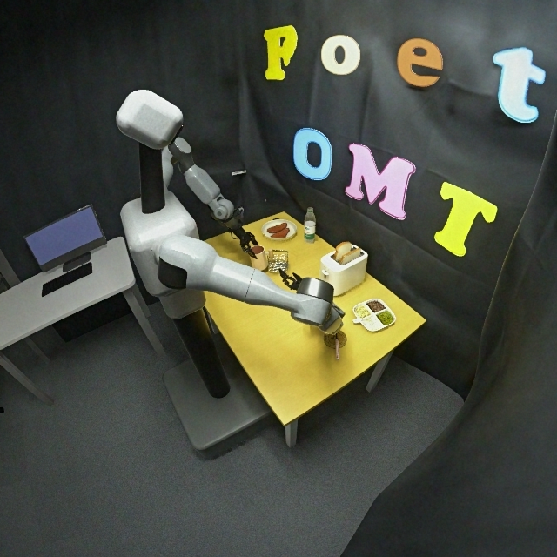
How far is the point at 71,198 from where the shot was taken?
1520mm

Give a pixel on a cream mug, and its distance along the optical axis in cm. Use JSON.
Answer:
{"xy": [257, 250], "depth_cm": 146.8}

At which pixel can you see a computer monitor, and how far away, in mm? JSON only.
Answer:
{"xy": [73, 238], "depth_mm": 1544}

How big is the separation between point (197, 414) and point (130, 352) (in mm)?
939

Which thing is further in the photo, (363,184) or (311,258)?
(311,258)

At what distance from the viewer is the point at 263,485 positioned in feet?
4.323

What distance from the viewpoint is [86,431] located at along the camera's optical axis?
1.484 metres

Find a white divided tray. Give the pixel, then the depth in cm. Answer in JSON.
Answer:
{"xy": [357, 321], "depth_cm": 120.9}

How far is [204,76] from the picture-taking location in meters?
1.501

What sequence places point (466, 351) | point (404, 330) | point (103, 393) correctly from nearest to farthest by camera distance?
point (404, 330), point (466, 351), point (103, 393)

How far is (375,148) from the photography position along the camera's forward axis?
1176 millimetres

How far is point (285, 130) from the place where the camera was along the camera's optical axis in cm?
155.3

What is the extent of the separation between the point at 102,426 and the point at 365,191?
2191 mm

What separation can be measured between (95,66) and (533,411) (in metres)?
2.300

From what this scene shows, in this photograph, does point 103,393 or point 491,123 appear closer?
point 491,123

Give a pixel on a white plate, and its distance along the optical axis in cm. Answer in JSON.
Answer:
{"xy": [278, 221], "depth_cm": 183.0}

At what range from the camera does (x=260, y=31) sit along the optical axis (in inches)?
51.32

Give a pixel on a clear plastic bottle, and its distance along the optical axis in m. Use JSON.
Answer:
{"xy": [310, 220], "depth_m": 1.564}

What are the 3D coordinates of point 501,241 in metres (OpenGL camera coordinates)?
(0.930, 0.154, -0.942)

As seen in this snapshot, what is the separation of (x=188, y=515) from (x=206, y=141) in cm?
233.1

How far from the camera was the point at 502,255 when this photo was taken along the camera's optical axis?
971 mm

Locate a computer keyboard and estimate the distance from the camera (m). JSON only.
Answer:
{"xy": [57, 285], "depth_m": 1.453}

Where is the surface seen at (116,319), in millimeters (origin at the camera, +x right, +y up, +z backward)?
(-1431, -365, -2247)
